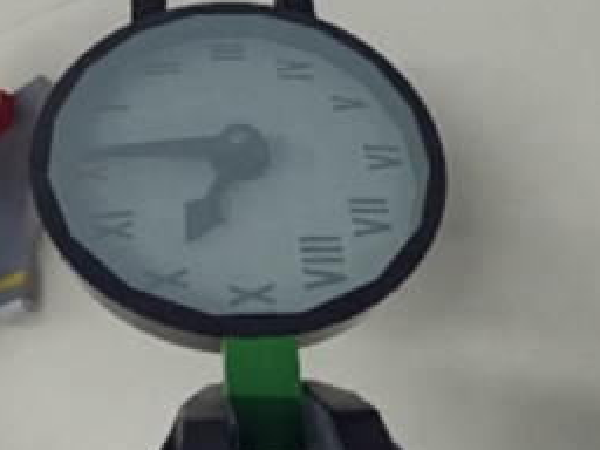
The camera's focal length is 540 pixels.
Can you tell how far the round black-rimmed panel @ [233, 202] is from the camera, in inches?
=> Around 4.4 inches.
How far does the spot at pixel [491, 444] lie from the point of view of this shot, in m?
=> I'd estimate 0.149 meters.
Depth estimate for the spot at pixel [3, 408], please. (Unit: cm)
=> I'd estimate 23.2 centimeters.
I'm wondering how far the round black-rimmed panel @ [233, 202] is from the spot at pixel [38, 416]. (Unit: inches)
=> Close to 7.1 inches.
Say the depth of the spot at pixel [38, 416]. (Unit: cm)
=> About 22.1 centimeters.
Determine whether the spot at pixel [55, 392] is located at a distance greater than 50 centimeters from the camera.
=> No.
